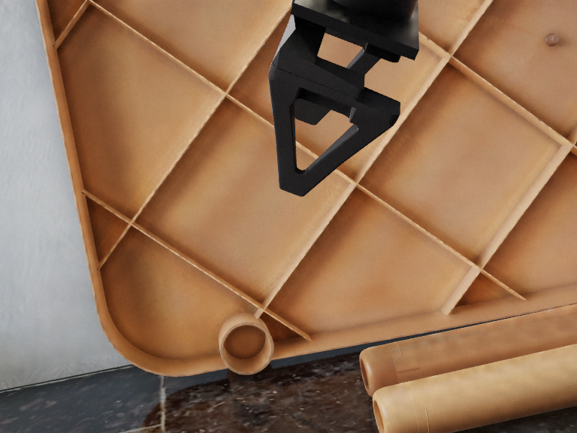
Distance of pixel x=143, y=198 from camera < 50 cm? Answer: nope
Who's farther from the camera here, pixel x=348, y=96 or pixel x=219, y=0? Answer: pixel x=219, y=0
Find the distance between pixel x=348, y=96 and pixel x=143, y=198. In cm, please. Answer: 31.5 cm
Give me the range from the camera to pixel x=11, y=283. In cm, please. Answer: 70.8 cm
